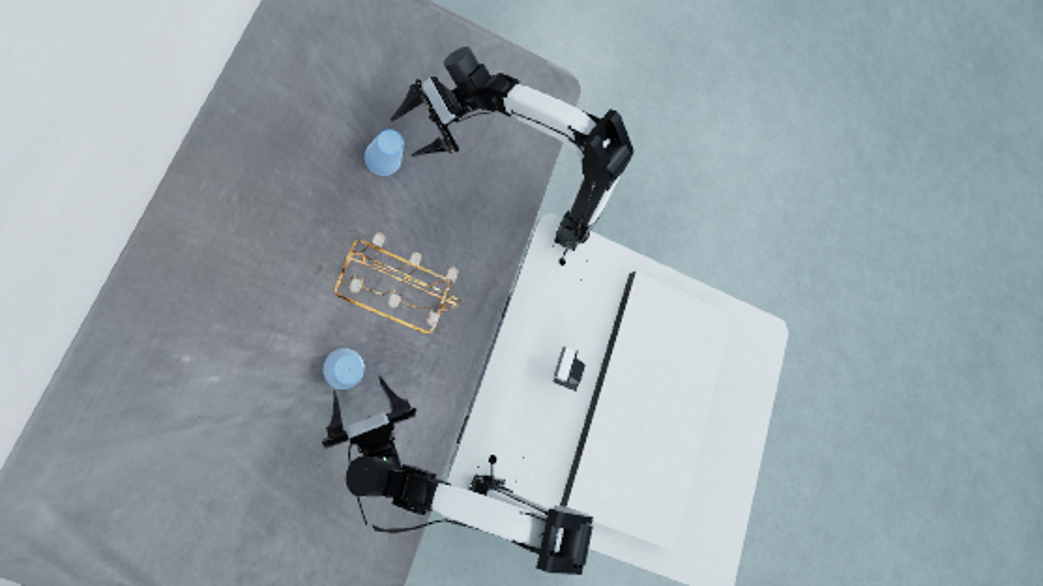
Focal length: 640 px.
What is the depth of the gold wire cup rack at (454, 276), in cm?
124.8
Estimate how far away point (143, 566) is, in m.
1.157
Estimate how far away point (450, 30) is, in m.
1.536
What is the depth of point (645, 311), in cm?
148.7
